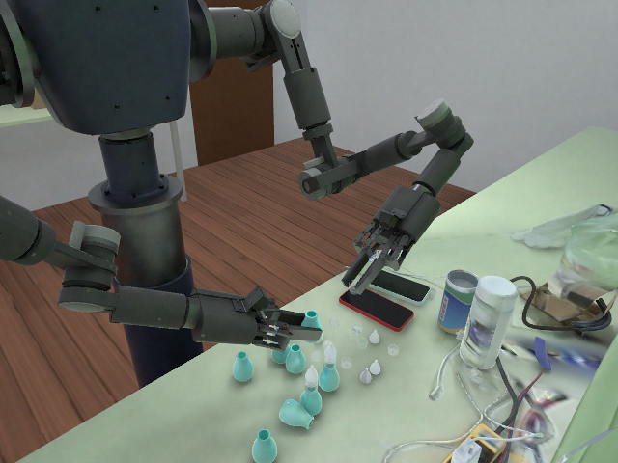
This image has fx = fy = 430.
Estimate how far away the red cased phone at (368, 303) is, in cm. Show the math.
Real size ≈ 15.9 cm
Opposite edges: (345, 292), (408, 323)
Apparent size = √((408 - 345)² + (323 - 292)²) = 70 px
Distance from the camera = focal length · real size / apparent size = 430 · 15.9 / 70 = 97.7 cm
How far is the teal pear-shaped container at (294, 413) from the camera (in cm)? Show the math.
Real size ≈ 5.3 cm
Opposite edges: (281, 407), (311, 422)
Apparent size = √((311 - 281)² + (422 - 407)²) = 34 px
Distance from the camera = focal length · real size / apparent size = 430 · 5.3 / 34 = 67.0 cm
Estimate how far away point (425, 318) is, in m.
0.92
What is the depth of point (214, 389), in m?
0.74
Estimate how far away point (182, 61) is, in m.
0.78
